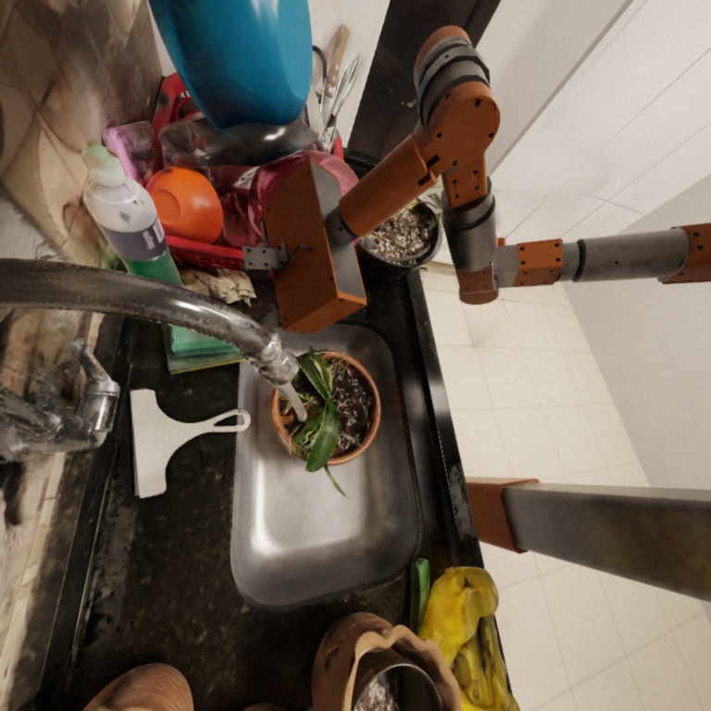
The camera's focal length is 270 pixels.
quick check: the wooden handled knife at pixel (332, 80) or the metal tap at pixel (76, 280) closer to cam? metal tap
i need the depth for the grey container at pixel (247, 144)
Answer in cm. 40.8
How far is the spot at (452, 582) from me, looking through this camera? Answer in cm. 41.3
Length of the straight line joining the grey container at pixel (247, 144) and the spot at (502, 505)? Answer in cm. 86.0
I wonder if the detergent bottle at pixel (120, 205) is further away from the camera than the spot at (231, 467). No
Tell me if the spot at (94, 620) is nearer to the camera than 54 centimeters. Yes
